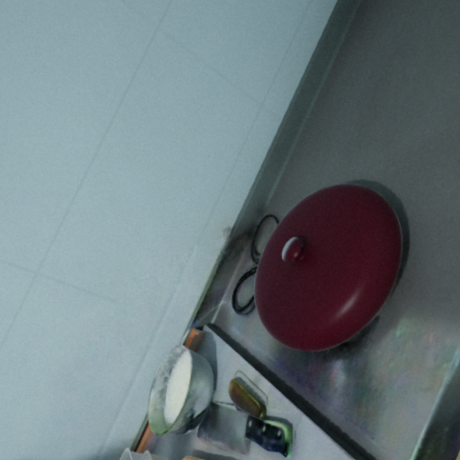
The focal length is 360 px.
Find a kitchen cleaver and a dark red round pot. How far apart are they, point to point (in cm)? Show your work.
Kitchen cleaver: pixel (225, 419), depth ~ 68.2 cm
Dark red round pot: pixel (311, 292), depth ~ 52.2 cm
Offset across the image ~ 29.1 cm
Depth offset = 68.2 - 52.2 = 16.0 cm
Distance = sqrt(offset across the image**2 + depth offset**2) = sqrt(29.1**2 + 16.0**2) = 33.2 cm
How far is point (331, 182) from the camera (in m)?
0.76
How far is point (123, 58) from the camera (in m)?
0.77
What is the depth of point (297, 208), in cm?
64.9
